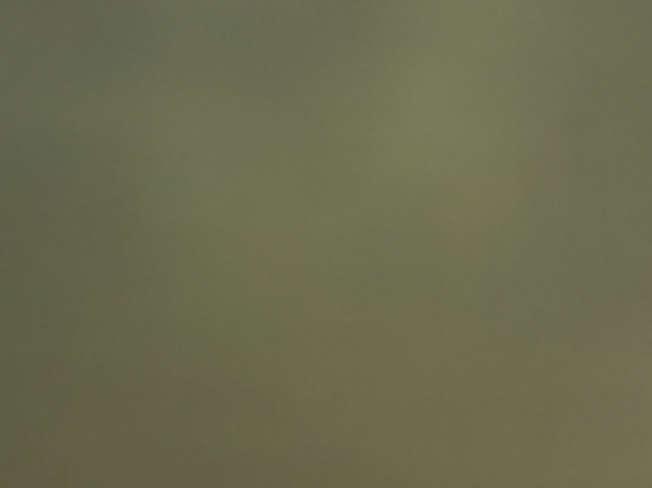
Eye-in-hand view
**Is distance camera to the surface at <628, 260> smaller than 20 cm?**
yes

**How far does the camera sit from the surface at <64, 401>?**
Roughly 10.4 cm.

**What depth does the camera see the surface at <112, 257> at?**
Its depth is about 10.3 cm.

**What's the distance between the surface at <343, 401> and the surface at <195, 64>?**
Roughly 2.8 cm in a straight line.

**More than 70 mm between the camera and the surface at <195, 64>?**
yes

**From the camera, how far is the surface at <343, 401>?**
10.2 cm.

